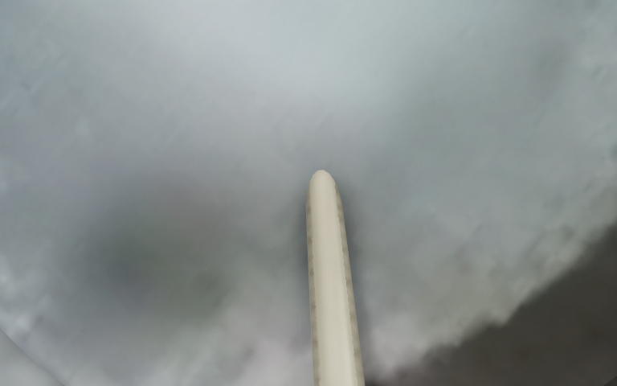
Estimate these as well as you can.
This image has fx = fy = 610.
Query: What's the z-distance of the spot at pixel [307, 352] from the camera?
1) 8 inches
2) 4 inches
3) 5 inches
4) 2 inches
Result: 1) 8 inches
Query: What's the depth of the spot at pixel [573, 0] in this frame?
1) 16 inches
2) 8 inches
3) 6 inches
4) 11 inches
Result: 2) 8 inches
Query: How distant is the spot at pixel [573, 0] from the spot at pixel [299, 325]?
1) 11 inches
2) 6 inches
Result: 2) 6 inches
Query: Can you tell how far the spot at pixel [569, 318] is from the camera?
1) 8 inches
2) 5 inches
Result: 1) 8 inches
Query: Depth estimate for the spot at pixel [530, 264], please.
1) 8 inches
2) 3 inches
3) 5 inches
4) 13 inches
Result: 1) 8 inches
Query: Find the distance between the spot at pixel [569, 318] and the spot at pixel [319, 251].
1) 3 inches
2) 2 inches
Result: 1) 3 inches
